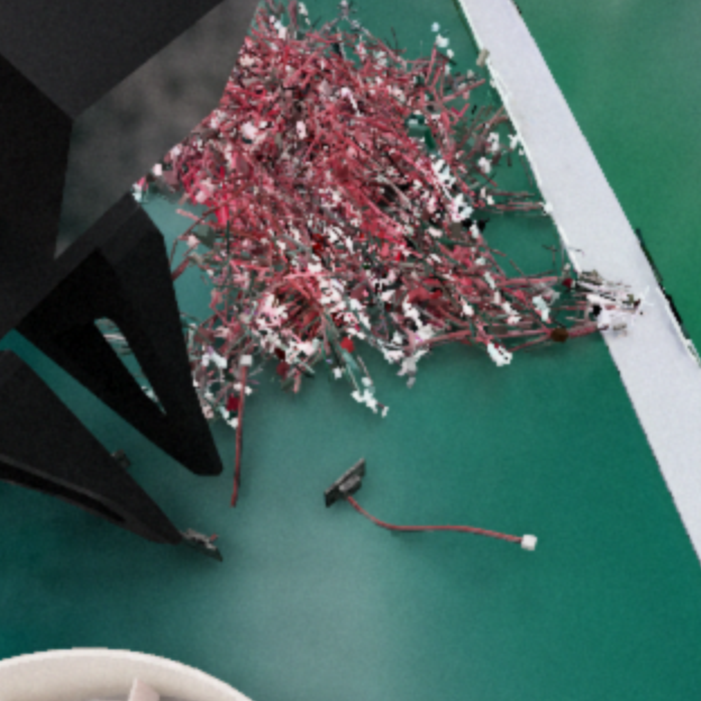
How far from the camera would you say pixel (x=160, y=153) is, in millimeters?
101 millimeters
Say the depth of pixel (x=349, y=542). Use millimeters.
206 millimeters
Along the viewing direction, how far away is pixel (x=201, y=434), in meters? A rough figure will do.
0.18 meters
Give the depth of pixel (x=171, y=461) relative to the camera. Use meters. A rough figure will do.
0.24 meters
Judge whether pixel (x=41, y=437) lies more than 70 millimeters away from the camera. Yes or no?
yes
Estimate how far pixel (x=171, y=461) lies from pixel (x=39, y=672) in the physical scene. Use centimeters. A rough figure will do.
12 centimeters
